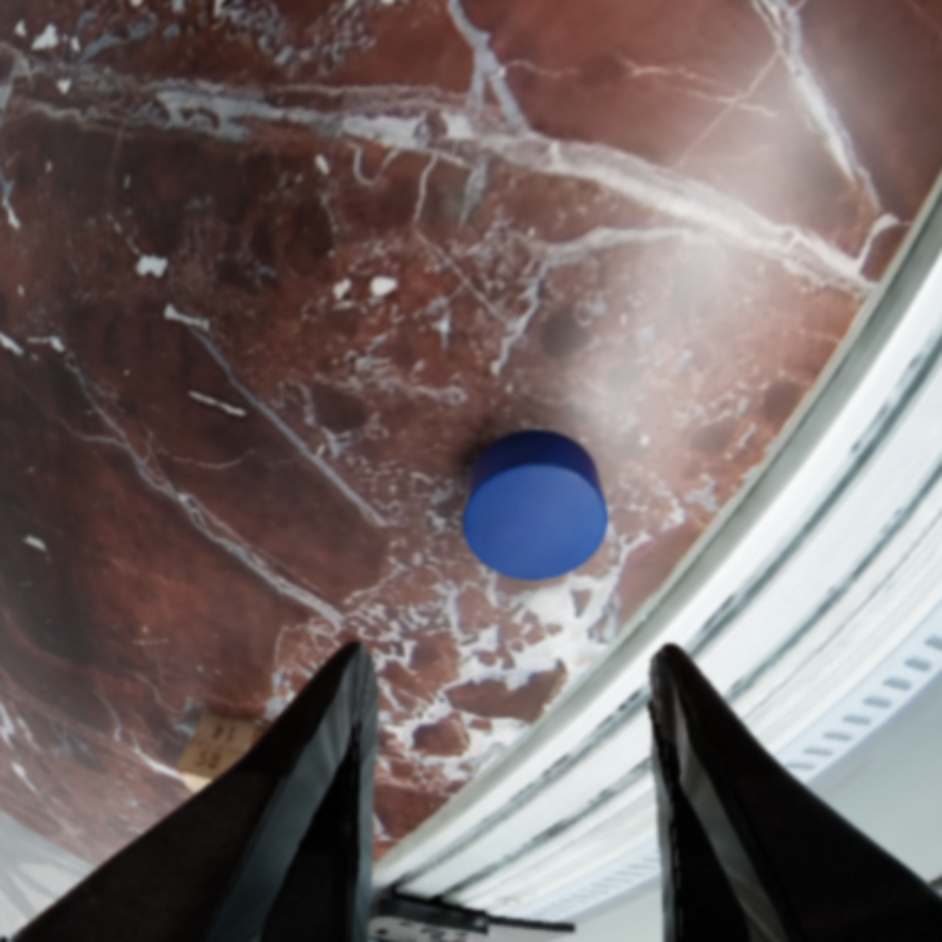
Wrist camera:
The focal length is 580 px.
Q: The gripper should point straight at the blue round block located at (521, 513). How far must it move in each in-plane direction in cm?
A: 0.1 cm right; 1.4 cm up.
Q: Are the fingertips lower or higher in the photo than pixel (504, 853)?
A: Higher.
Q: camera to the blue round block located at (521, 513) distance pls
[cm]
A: 11.6 cm.
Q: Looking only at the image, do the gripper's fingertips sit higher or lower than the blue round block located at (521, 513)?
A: Lower.
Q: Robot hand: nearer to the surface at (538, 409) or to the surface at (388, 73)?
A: The surface at (538, 409).
